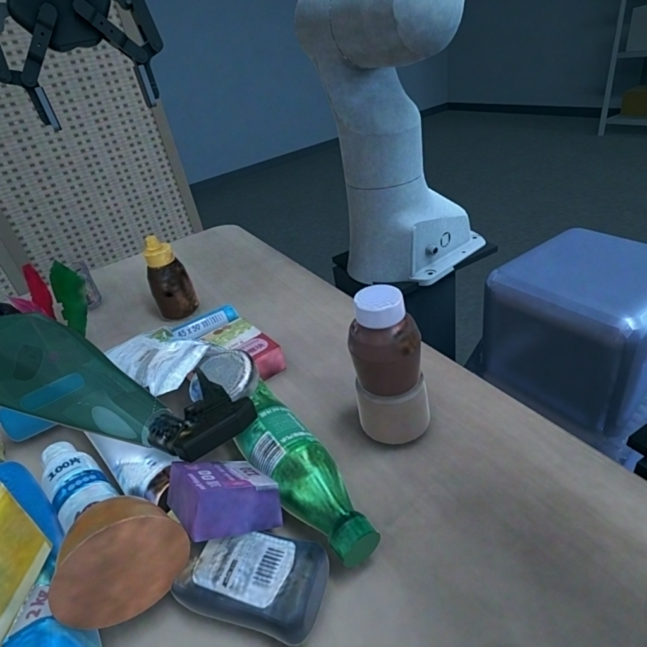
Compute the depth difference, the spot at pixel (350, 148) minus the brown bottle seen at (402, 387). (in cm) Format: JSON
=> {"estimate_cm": 20.6}
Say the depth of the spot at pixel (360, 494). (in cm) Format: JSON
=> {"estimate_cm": 38.9}
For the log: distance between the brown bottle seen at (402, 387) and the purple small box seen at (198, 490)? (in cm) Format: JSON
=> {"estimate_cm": 18.2}
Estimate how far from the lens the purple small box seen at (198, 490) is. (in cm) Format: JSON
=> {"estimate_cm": 31.8}
